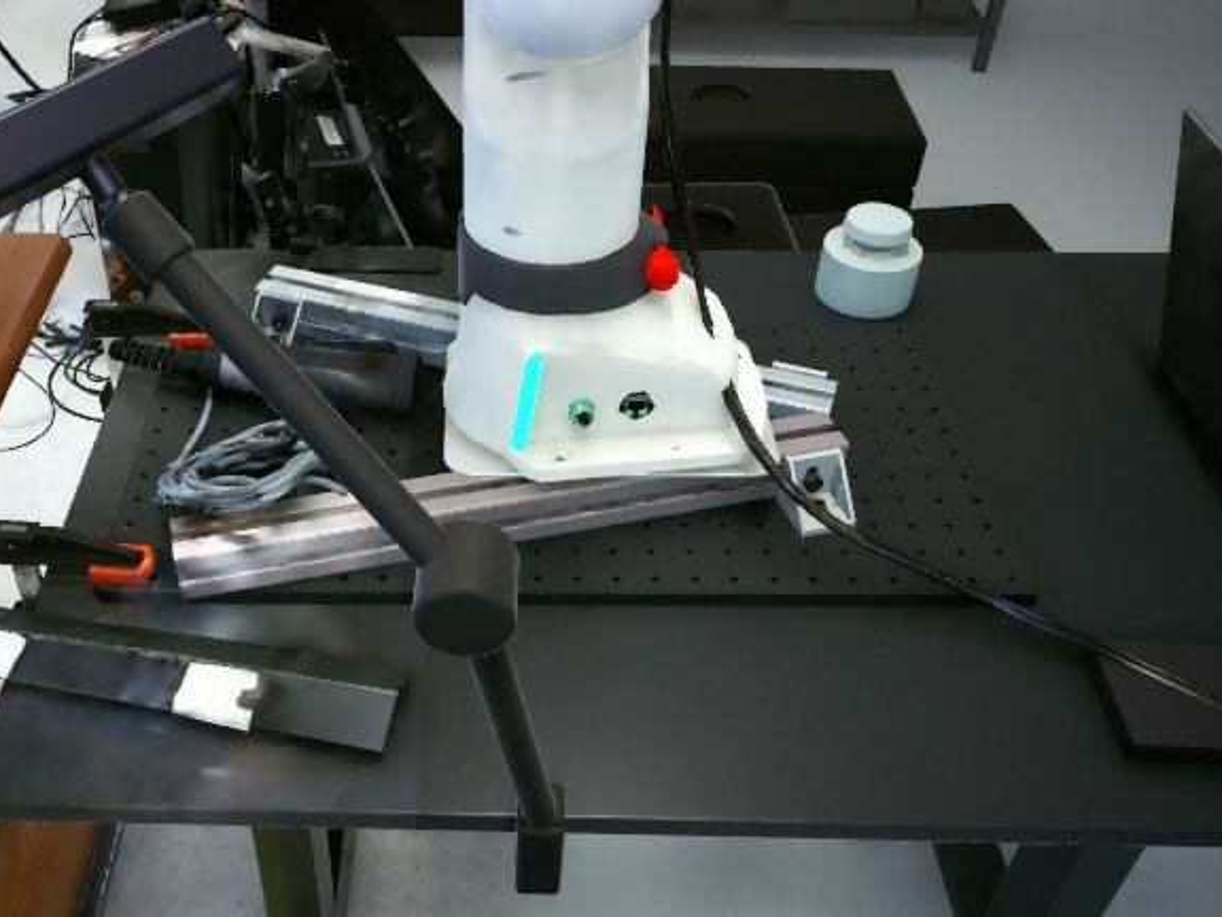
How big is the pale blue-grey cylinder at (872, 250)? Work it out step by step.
Real span ≈ 9.5 cm
Edge pixels: (858, 316), (882, 204)
Span in the image = √((882 − 858)² + (316 − 204)²) = 115 px
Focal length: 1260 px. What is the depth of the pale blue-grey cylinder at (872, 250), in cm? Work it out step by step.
Distance = focal length × real span ÷ span in the image = 1260 × 9.5 ÷ 115 = 104.1 cm
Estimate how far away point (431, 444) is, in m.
0.925
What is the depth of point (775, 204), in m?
1.432
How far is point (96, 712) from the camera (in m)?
0.759
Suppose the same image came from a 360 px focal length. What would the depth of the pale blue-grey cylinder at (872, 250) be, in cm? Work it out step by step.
Distance = focal length × real span ÷ span in the image = 360 × 9.5 ÷ 115 = 29.7 cm
